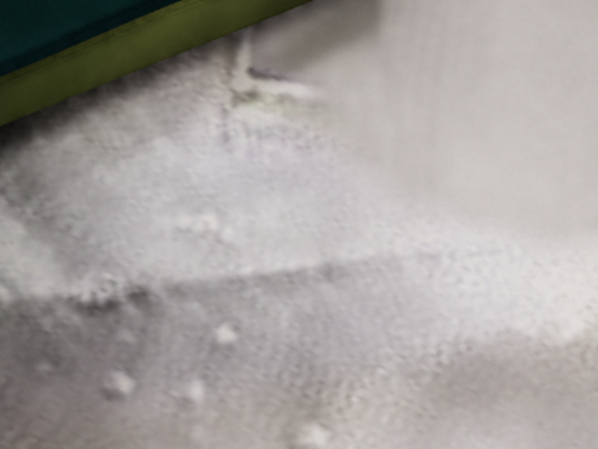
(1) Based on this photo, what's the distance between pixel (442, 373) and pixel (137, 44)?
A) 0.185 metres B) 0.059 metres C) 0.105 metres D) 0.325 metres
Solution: C
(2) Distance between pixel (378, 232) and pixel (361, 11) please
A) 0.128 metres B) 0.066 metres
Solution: B
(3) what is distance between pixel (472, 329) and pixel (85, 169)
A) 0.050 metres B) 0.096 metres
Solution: B
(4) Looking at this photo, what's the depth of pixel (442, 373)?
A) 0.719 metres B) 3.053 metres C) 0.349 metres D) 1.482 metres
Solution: A
